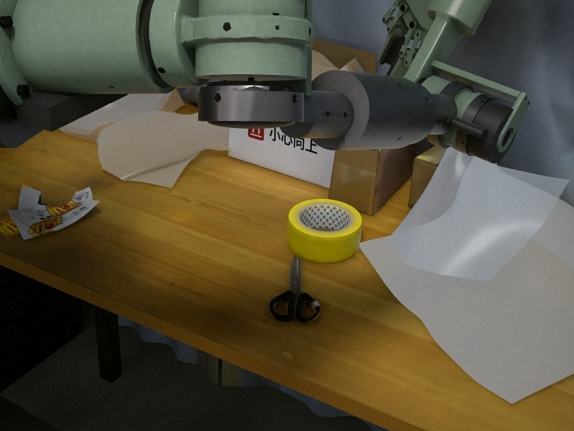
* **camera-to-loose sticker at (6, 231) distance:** 1.34 meters
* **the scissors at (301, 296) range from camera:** 1.22 meters
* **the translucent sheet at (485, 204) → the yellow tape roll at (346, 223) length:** 0.23 meters
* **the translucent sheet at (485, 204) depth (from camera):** 1.22 meters
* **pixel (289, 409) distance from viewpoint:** 2.08 meters
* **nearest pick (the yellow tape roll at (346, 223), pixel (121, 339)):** the yellow tape roll at (346, 223)
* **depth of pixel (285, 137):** 1.49 meters
